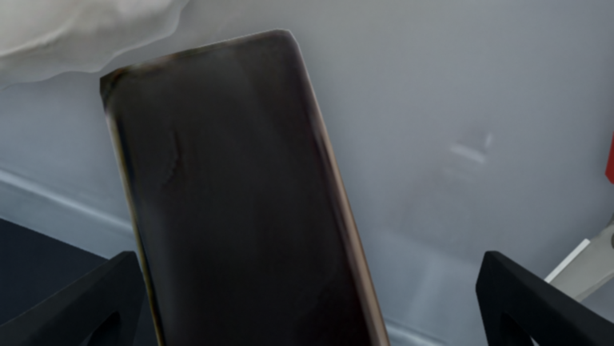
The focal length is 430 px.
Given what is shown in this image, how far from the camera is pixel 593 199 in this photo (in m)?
0.15

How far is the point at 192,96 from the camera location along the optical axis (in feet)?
0.47

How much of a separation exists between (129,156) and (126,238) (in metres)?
0.03

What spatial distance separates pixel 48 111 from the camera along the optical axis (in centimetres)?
15.9

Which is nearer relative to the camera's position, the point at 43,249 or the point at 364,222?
the point at 364,222

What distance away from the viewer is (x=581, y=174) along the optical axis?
0.16 m

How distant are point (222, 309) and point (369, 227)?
0.06m

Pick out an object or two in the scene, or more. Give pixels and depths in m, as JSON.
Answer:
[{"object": "smartphone", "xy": [201, 191], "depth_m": 0.142}]

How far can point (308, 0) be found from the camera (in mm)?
159

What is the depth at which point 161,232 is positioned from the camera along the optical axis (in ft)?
0.46

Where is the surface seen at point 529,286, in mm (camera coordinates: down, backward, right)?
(23, -87, 45)

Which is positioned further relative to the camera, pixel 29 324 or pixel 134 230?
pixel 134 230

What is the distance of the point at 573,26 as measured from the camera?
157 millimetres

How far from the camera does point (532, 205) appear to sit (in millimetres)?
155

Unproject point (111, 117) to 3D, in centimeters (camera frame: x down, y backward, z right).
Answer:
(-1.9, -14.3, -6.5)

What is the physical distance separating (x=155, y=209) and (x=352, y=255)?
0.07m

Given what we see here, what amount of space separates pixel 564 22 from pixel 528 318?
0.12 meters
